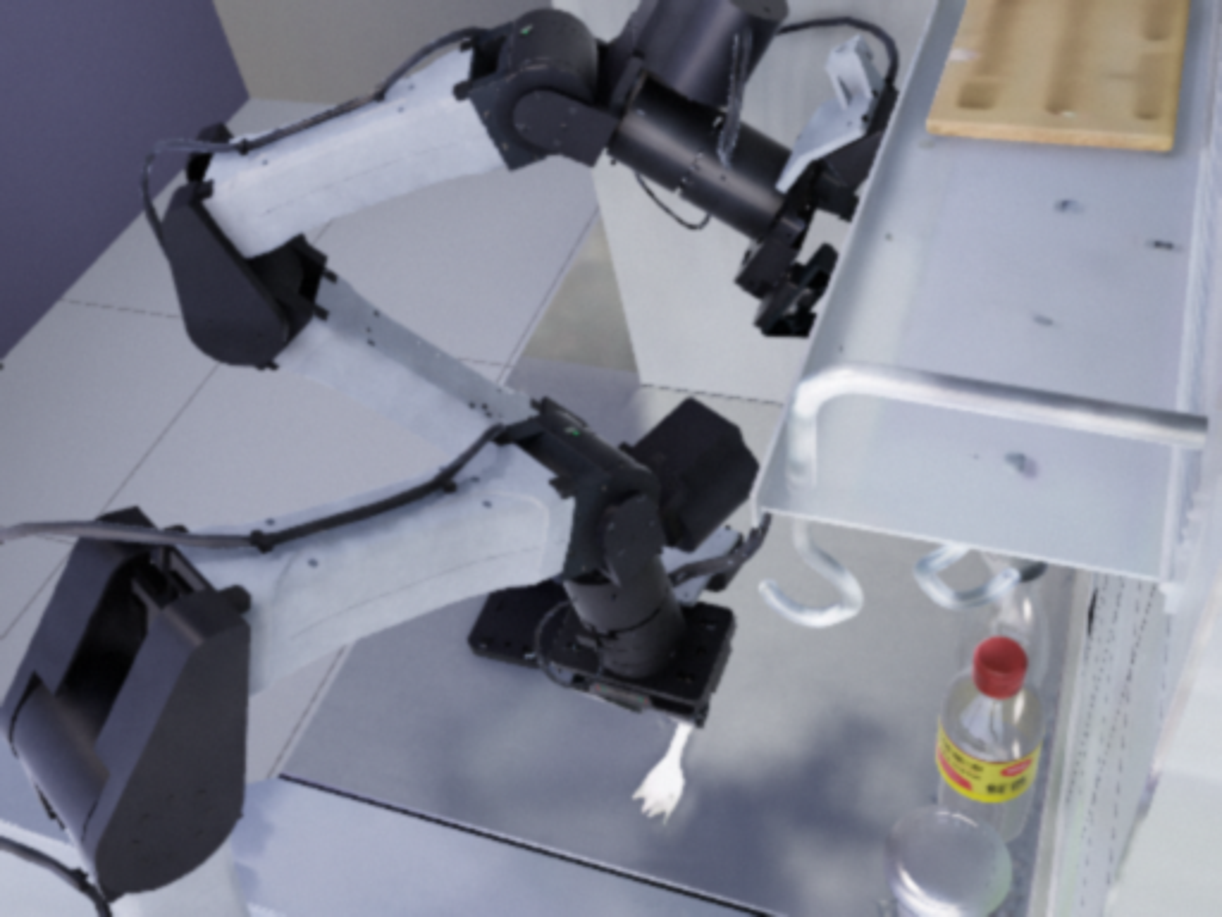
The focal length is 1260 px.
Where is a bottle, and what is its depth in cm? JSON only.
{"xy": [1001, 746], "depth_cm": 71.9}
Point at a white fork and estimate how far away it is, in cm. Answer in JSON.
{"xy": [652, 789], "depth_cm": 89.1}
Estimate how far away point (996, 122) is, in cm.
51.2
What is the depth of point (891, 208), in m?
0.494
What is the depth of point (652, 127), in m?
0.721
